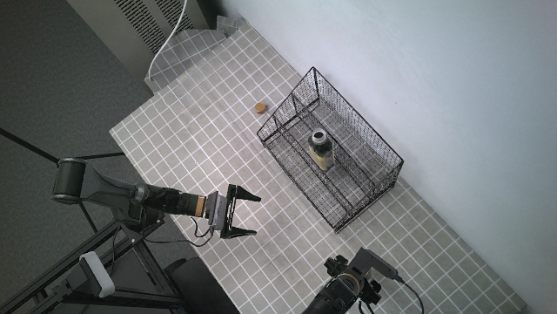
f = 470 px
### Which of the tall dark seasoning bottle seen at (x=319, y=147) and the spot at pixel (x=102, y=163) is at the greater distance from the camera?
the spot at pixel (x=102, y=163)

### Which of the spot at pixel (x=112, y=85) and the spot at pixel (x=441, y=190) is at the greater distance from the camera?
the spot at pixel (x=112, y=85)

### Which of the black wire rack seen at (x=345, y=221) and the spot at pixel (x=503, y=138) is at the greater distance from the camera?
the black wire rack seen at (x=345, y=221)

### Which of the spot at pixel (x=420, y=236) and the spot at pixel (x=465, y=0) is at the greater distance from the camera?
the spot at pixel (x=420, y=236)

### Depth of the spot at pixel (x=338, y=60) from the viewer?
116cm

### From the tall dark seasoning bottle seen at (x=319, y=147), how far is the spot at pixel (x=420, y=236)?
40cm

